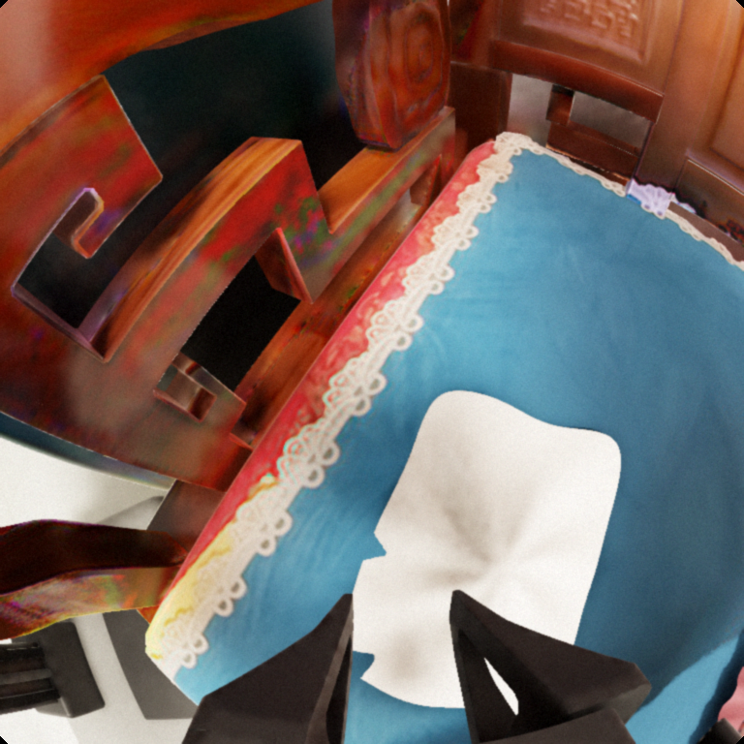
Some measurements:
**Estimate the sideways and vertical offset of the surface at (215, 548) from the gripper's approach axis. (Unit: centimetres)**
10.5 left and 3.1 down

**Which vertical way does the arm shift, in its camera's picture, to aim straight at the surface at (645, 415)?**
up

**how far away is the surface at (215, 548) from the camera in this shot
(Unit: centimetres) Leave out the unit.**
18.4

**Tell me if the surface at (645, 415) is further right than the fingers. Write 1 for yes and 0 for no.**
1

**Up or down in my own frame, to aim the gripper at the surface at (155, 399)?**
up

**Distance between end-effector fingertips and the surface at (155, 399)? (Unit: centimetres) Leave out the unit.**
12.6

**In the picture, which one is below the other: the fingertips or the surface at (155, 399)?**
the fingertips

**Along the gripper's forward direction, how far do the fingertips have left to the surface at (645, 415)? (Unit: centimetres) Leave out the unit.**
8.6

